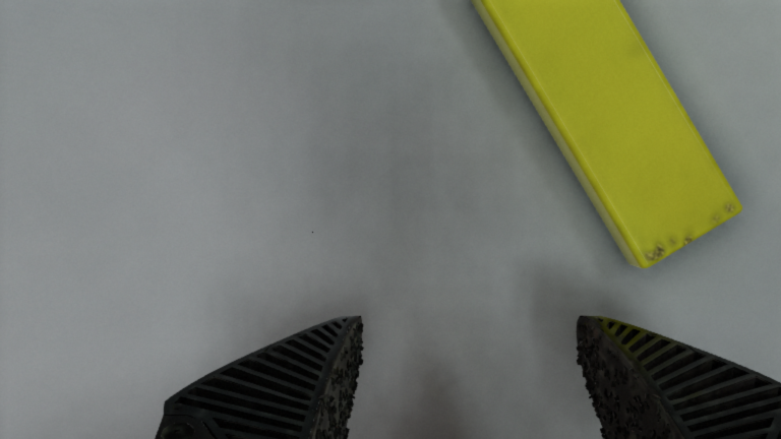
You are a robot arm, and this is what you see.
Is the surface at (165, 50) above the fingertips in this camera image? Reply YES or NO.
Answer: YES
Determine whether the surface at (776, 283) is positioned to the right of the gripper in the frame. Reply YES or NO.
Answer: YES
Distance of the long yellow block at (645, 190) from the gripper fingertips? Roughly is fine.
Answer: 7 cm
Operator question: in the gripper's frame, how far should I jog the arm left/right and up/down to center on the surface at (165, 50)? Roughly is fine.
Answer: 8 cm to the left; 5 cm up
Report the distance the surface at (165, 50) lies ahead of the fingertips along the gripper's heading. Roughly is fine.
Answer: 7 cm
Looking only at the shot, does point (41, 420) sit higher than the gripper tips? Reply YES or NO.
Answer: NO
